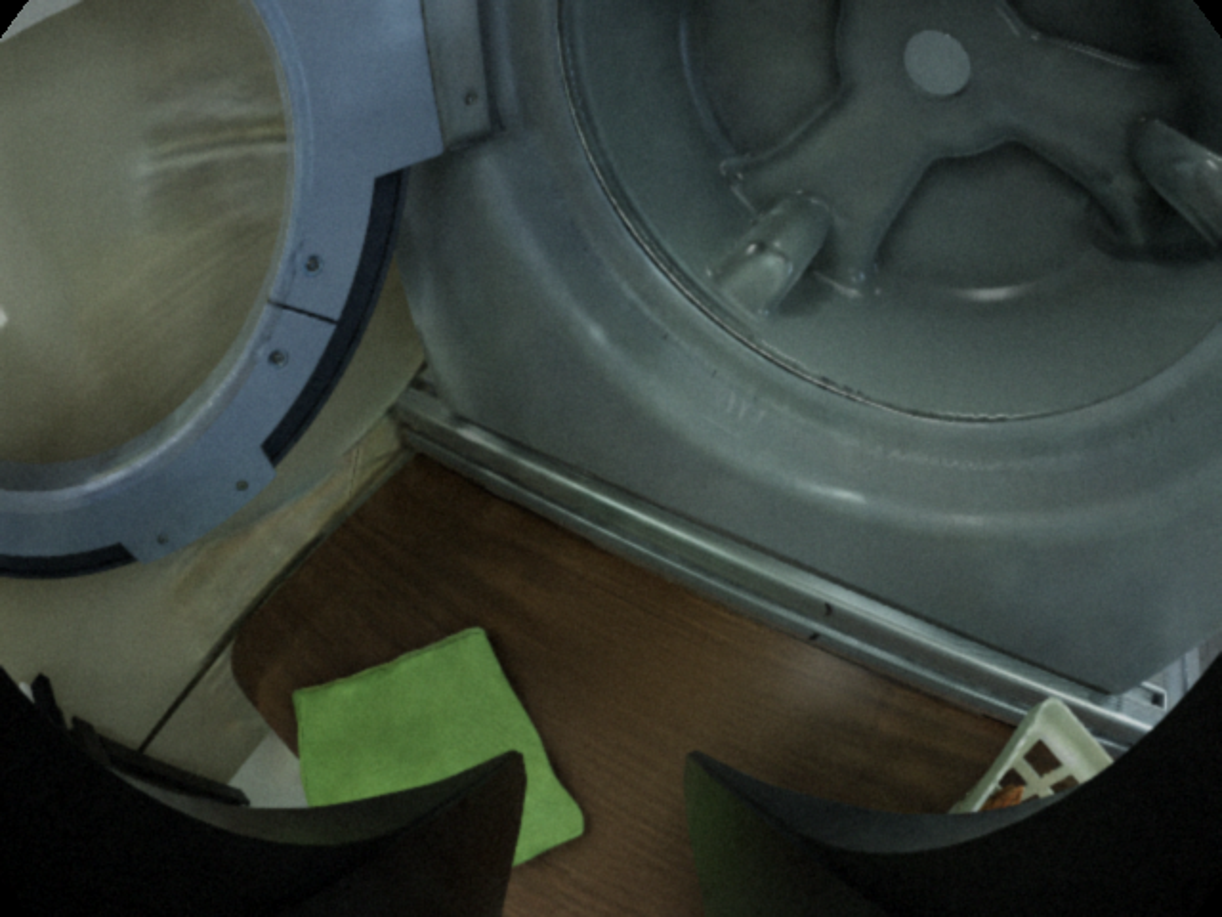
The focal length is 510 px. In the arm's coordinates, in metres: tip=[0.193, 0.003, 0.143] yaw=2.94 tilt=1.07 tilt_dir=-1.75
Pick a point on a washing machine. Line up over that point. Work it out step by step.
Washing machine: at (997, 547)
Spot straight below the gripper: (615, 796)
Error right in the picture ≈ 0.125 m
Error up in the picture ≈ 0.050 m
Picture right, in the arm's axes = (cos(yaw), sin(yaw)) = (cos(2.94), sin(2.94)) = (-0.980, 0.200)
Picture up, in the arm's axes = (-sin(yaw), cos(yaw)) = (-0.200, -0.980)
Move = error right × picture right + error up × picture up = 0.125 × (-0.980, 0.200) + 0.050 × (-0.200, -0.980) = (-0.133, -0.024) m
Target = tip + move = (0.193, 0.003) + (-0.133, -0.024) = (0.060, -0.021) m
Distance to move = √((-0.133)² + (-0.024)²) = 0.135 m
Lined up before the move (within 0.02 m)? 0.135 ≥ 0.02, so no
